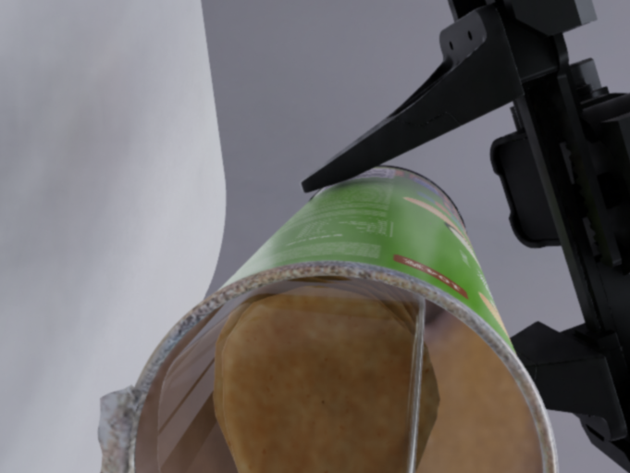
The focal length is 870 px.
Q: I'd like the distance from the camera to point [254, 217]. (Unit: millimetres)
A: 1052 millimetres.
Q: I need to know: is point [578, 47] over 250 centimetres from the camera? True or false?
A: False.
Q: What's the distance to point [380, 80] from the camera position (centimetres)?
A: 123.4 centimetres.
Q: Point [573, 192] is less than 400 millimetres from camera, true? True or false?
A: True.
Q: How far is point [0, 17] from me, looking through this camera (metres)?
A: 0.271 metres.
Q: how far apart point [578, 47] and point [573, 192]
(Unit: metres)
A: 1.075 metres.
